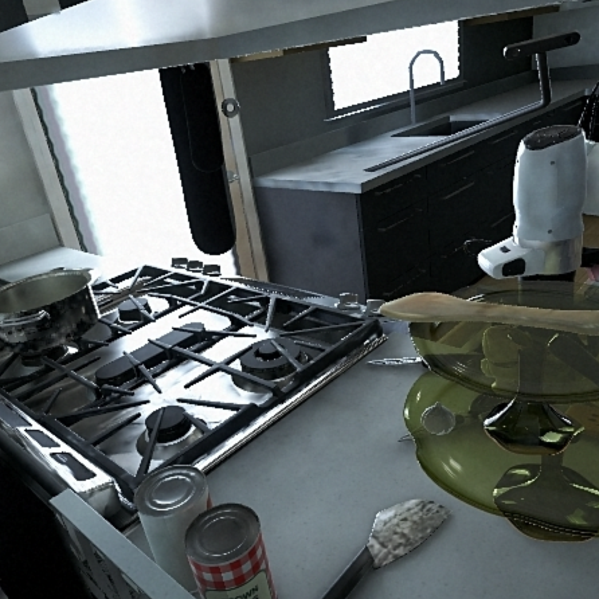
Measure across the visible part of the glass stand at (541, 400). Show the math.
Actual size ~ 12.4 cm
Edges: (541, 327), (542, 455)
Size in the image = sqrt((542 - 541)**2 + (455 - 327)**2) = 128 px
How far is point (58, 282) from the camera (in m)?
1.222
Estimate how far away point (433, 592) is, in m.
0.547
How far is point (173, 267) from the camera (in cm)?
149.4
